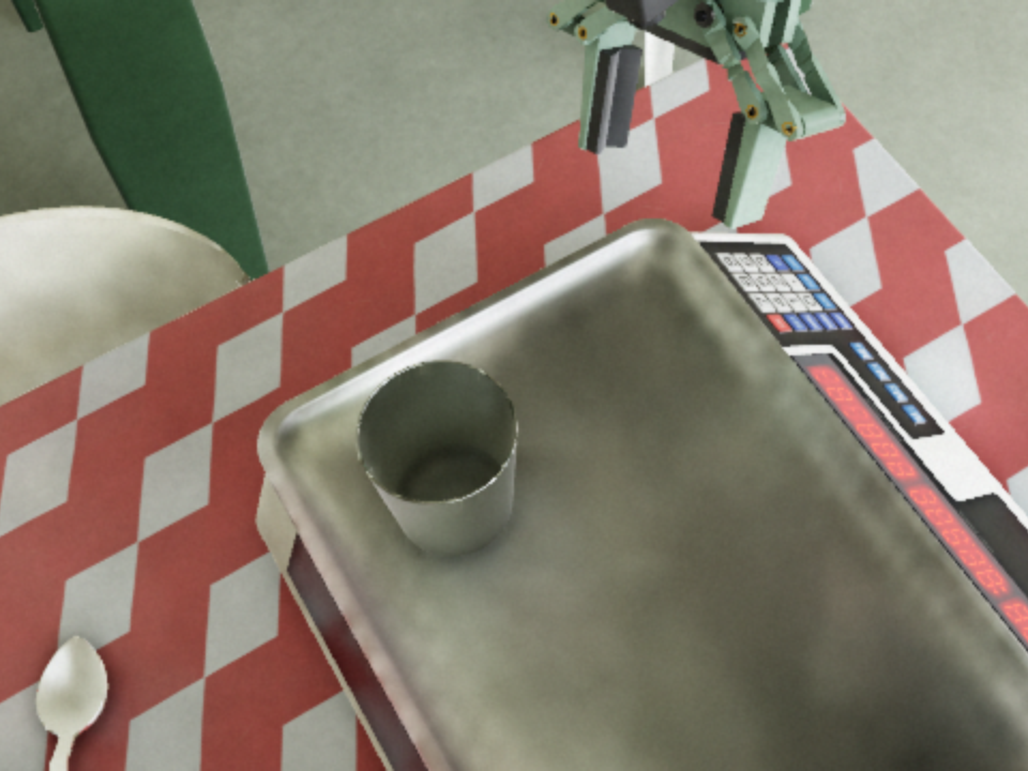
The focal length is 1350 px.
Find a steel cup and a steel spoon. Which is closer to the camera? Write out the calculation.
Steel cup: at (412, 425), depth ≈ 61.0 cm
Steel spoon: at (67, 703), depth ≈ 68.7 cm
Depths: 61.0 < 68.7
Closer: steel cup
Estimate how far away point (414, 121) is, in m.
1.823
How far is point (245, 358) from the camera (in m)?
0.789
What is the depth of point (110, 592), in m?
0.722
